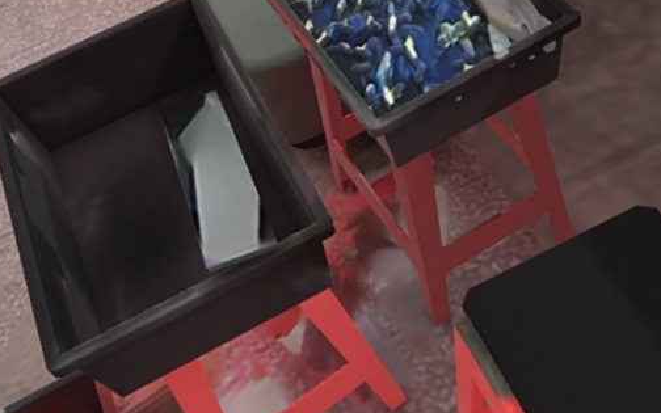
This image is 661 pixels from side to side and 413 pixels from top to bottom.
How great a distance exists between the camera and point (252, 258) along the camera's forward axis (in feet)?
2.867

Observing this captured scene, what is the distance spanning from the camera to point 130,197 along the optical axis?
1.130 m

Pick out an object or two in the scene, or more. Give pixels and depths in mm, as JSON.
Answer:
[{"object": "red plastic stool", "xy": [479, 240], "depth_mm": 1328}]

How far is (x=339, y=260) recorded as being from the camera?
5.028 feet

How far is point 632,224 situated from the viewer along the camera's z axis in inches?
36.18

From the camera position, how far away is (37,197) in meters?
1.059

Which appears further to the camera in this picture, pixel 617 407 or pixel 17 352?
pixel 17 352

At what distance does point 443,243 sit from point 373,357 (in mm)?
318

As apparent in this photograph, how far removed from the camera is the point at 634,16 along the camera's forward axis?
5.571ft

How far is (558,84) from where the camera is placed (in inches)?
64.67

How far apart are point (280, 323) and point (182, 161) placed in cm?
55.8

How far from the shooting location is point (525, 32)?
102.2 centimetres

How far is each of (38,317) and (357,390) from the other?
60.9 cm

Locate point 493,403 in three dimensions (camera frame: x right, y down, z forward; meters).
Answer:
(0.162, 0.194, 0.894)

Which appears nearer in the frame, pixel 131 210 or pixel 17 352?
pixel 131 210

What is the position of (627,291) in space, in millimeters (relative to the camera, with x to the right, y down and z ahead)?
(293, 84, 877)

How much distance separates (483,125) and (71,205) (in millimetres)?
786
